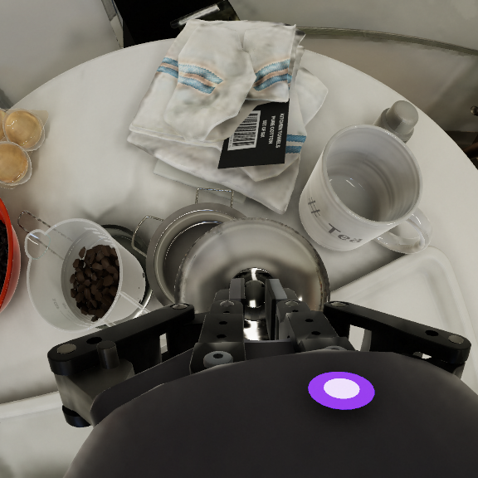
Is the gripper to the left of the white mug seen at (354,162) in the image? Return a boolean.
true
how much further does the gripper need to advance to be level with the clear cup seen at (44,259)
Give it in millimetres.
54 millimetres
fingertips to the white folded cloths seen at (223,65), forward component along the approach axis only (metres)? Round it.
0.13 metres
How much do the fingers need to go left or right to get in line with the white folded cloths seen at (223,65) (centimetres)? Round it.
left by 2 centimetres
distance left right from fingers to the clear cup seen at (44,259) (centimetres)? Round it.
left by 17 centimetres
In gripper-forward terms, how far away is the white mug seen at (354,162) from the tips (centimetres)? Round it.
12 centimetres
